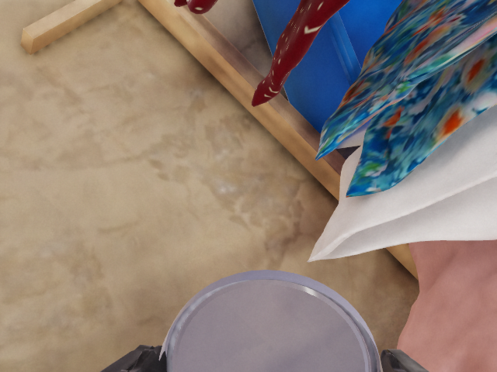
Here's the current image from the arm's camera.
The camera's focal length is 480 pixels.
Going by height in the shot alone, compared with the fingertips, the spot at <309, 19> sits higher.
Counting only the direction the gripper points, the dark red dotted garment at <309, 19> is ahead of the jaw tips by 13.6 centimeters.
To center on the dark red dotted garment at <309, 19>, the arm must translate right.
